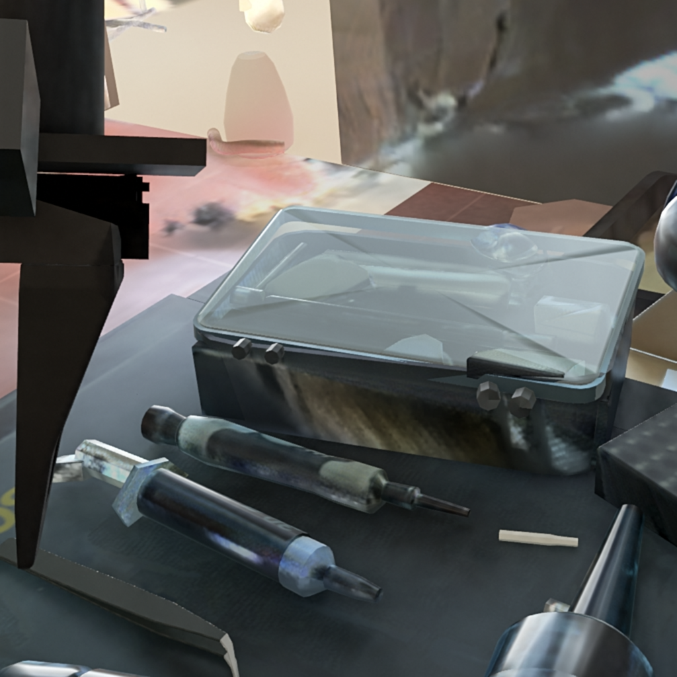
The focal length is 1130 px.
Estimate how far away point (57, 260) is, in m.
0.239
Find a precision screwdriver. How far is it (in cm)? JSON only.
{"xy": [232, 456], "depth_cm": 41.4}
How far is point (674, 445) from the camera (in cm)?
38.6
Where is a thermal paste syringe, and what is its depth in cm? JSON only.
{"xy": [314, 573], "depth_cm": 35.4}
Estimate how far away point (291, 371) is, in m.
0.424
